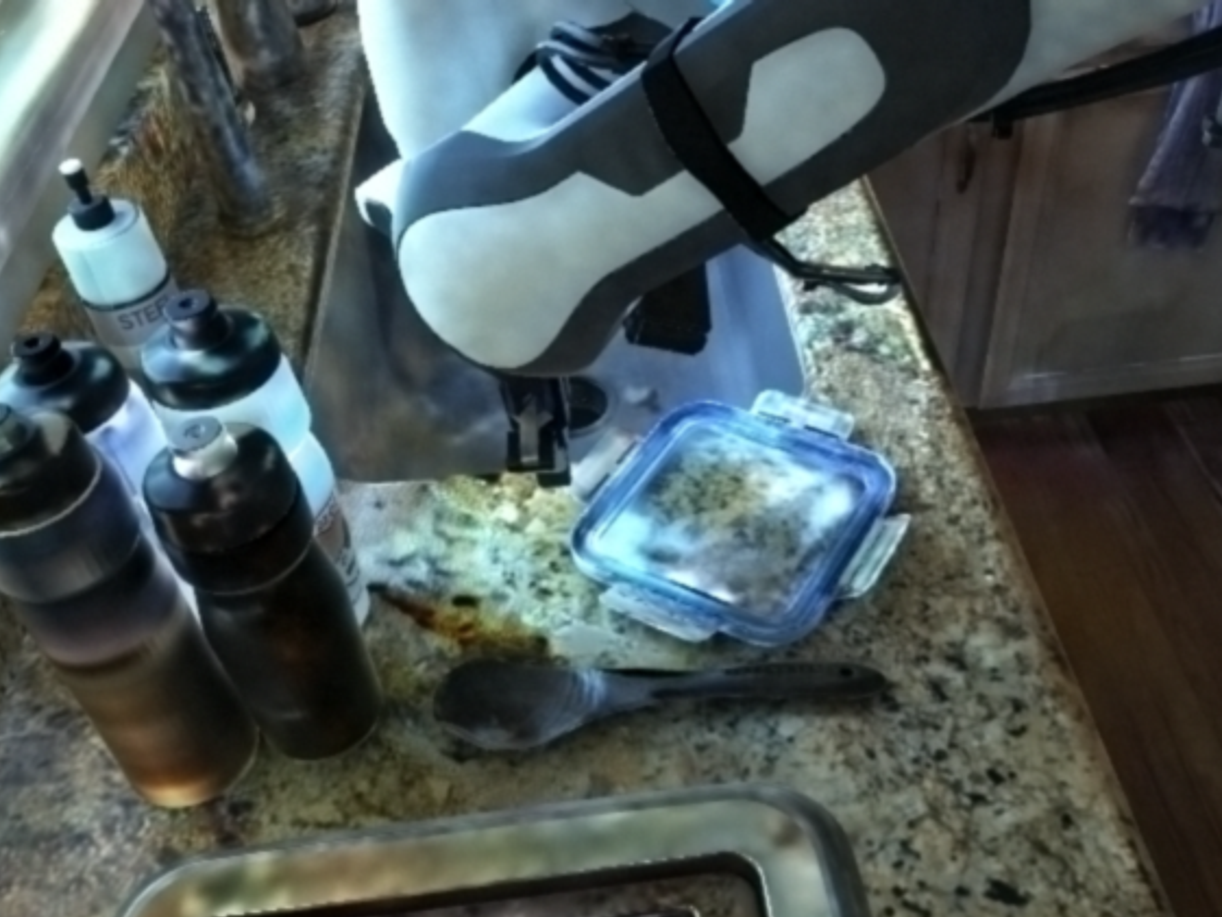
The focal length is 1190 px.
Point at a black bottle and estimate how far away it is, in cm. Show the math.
Location: (251, 600)
Opposite edges: (217, 657), (350, 598)
Size in pixels = √((350 − 217)² + (657 − 598)²) = 145 px
Actual size ≈ 7.2 cm
Depth = focal length × actual size / size in pixels = 1190 × 7.2 / 145 = 59.1 cm
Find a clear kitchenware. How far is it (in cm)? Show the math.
Location: (711, 502)
Opposite edges: (571, 549), (892, 499)
Size in pixels = √((892 − 571)² + (549 − 499)²) = 325 px
Actual size ≈ 20.8 cm
Depth = focal length × actual size / size in pixels = 1190 × 20.8 / 325 = 76.2 cm
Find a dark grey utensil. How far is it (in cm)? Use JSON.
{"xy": [475, 689], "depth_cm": 68.6}
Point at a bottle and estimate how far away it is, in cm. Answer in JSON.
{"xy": [103, 615], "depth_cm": 55.1}
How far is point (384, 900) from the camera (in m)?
0.40
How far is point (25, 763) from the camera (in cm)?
69.2
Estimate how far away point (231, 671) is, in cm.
60.7
